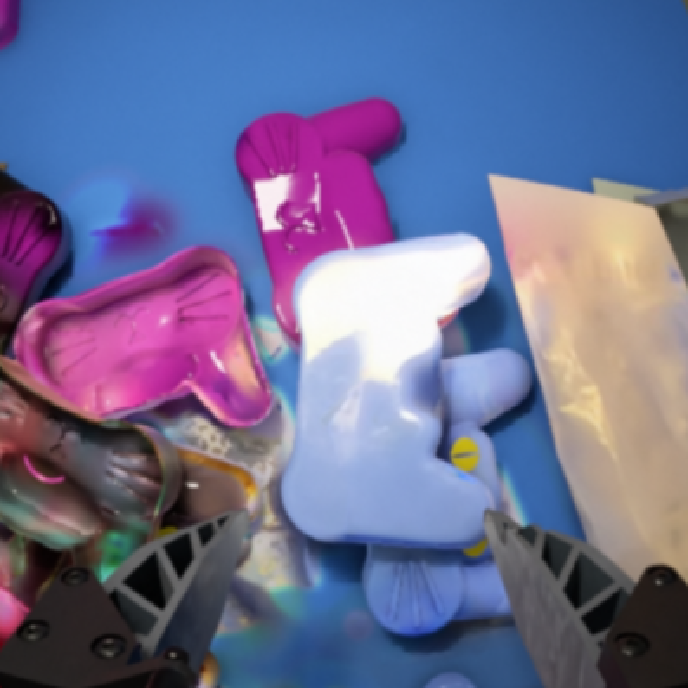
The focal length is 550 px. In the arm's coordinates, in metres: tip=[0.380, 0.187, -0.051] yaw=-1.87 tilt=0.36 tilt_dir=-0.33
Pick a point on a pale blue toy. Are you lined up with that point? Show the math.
Pale blue toy: at (350, 467)
Where the gripper would land: (362, 497)
Error right in the picture ≈ -0.004 m
Error up in the picture ≈ 0.011 m
Picture right, in the arm's axes = (cos(yaw), sin(yaw)) = (cos(-1.87), sin(-1.87)) = (-0.295, -0.956)
Picture up, in the arm's axes = (-sin(yaw), cos(yaw)) = (0.956, -0.295)
Move = error right × picture right + error up × picture up = -0.004 × (-0.295, -0.956) + 0.011 × (0.956, -0.295) = (0.012, 0.001) m
New position = tip + move = (0.380, 0.187) + (0.012, 0.001) = (0.392, 0.188) m
Distance to move = √(0.012² + 0.001²) = 0.012 m
Lined up (within 0.02 m)? 0.012 < 0.02, so yes
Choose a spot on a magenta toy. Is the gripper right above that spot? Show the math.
Magenta toy: at (196, 300)
Where the gripper would land: (362, 497)
Error right in the picture ≈ -0.077 m
Error up in the picture ≈ 0.084 m
Picture right, in the arm's axes = (cos(yaw), sin(yaw)) = (cos(-1.87), sin(-1.87)) = (-0.295, -0.956)
Picture up, in the arm's axes = (-sin(yaw), cos(yaw)) = (0.956, -0.295)
Move = error right × picture right + error up × picture up = -0.077 × (-0.295, -0.956) + 0.084 × (0.956, -0.295) = (0.103, 0.049) m
New position = tip + move = (0.380, 0.187) + (0.103, 0.049) = (0.483, 0.236) m
Distance to move = √(0.103² + 0.049²) = 0.114 m
Lined up (within 0.02 m)? 0.114 ≥ 0.02, so no
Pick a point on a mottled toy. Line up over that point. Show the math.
Mottled toy: at (101, 512)
Where the gripper would land: (362, 497)
Error right in the picture ≈ -0.108 m
Error up in the picture ≈ -0.012 m
Picture right, in the arm's axes = (cos(yaw), sin(yaw)) = (cos(-1.87), sin(-1.87)) = (-0.295, -0.956)
Picture up, in the arm's axes = (-sin(yaw), cos(yaw)) = (0.956, -0.295)
Move = error right × picture right + error up × picture up = -0.108 × (-0.295, -0.956) + (-0.012) × (0.956, -0.295) = (0.020, 0.107) m
New position = tip + move = (0.380, 0.187) + (0.020, 0.107) = (0.400, 0.294) m
Distance to move = √(0.020² + 0.107²) = 0.109 m
Already lined up (within 0.02 m)? 0.109 ≥ 0.02, so no
